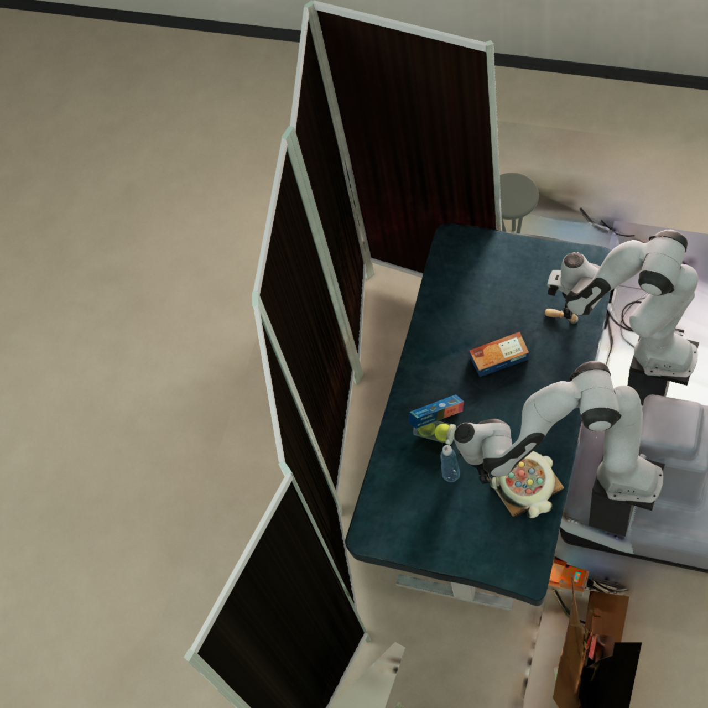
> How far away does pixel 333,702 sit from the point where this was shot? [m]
Its depth is about 4.63 m.
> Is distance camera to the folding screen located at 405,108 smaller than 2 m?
No.
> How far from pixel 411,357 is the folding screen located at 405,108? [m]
Looks like 0.92 m.
